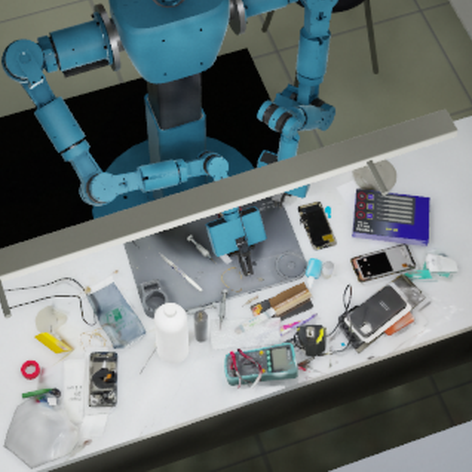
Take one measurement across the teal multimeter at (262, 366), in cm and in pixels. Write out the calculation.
True size ≈ 18.4 cm
Edge pixels: (224, 371), (296, 362)
Apparent size = √((296 − 224)² + (371 − 362)²) = 73 px
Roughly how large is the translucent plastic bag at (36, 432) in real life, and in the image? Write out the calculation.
True size ≈ 16.8 cm
Edge pixels: (5, 448), (68, 417)
Apparent size = √((68 − 5)² + (448 − 417)²) = 70 px
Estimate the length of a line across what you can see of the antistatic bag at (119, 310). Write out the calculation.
True size ≈ 9.3 cm
Edge pixels: (99, 322), (130, 304)
Apparent size = √((130 − 99)² + (322 − 304)²) = 36 px
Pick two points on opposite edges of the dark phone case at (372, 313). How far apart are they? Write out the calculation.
True size ≈ 15.2 cm
Edge pixels: (354, 328), (397, 293)
Apparent size = √((397 − 354)² + (328 − 293)²) = 55 px
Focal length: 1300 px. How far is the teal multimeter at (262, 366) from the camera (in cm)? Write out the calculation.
Distance = focal length × true size ÷ apparent size = 1300 × 18.4 ÷ 73 = 327.7 cm
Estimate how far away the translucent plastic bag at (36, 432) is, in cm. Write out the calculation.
Distance = focal length × true size ÷ apparent size = 1300 × 16.8 ÷ 70 = 312.0 cm
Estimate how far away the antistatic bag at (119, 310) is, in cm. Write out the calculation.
Distance = focal length × true size ÷ apparent size = 1300 × 9.3 ÷ 36 = 335.8 cm
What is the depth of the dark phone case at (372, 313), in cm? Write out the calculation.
Distance = focal length × true size ÷ apparent size = 1300 × 15.2 ÷ 55 = 359.3 cm
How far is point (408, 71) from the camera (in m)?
4.804
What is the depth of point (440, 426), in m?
4.035
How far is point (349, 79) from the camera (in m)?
4.782
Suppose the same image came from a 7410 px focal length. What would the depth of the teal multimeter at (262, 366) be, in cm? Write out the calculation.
Distance = focal length × true size ÷ apparent size = 7410 × 18.4 ÷ 73 = 1867.7 cm
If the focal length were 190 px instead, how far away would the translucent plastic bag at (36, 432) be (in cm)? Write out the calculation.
Distance = focal length × true size ÷ apparent size = 190 × 16.8 ÷ 70 = 45.6 cm
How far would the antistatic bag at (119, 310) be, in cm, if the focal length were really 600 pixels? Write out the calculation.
Distance = focal length × true size ÷ apparent size = 600 × 9.3 ÷ 36 = 155.0 cm
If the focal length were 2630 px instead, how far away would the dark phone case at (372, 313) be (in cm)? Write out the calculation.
Distance = focal length × true size ÷ apparent size = 2630 × 15.2 ÷ 55 = 726.8 cm
